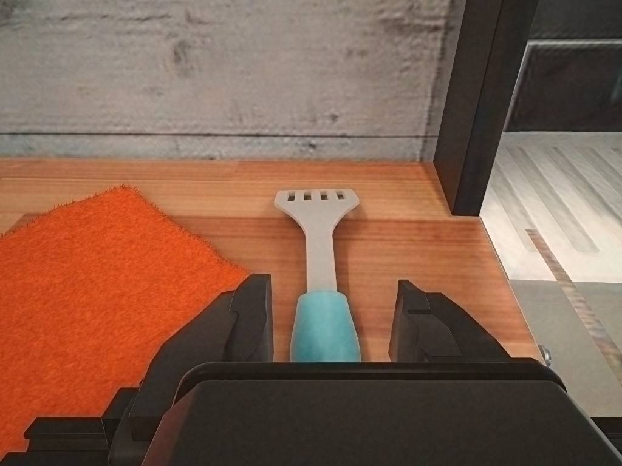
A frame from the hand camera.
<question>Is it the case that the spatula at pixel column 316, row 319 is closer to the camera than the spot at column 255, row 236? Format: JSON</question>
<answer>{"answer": true}</answer>
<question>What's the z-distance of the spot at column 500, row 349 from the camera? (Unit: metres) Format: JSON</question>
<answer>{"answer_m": 0.07}</answer>
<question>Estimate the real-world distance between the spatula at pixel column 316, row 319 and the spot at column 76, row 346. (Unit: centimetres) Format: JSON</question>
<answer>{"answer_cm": 7}</answer>
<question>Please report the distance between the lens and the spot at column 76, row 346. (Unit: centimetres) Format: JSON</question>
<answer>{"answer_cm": 11}</answer>
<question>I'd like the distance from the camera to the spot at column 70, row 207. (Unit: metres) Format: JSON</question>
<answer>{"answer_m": 0.16}</answer>
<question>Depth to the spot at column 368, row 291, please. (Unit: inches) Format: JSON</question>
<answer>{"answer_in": 5}</answer>
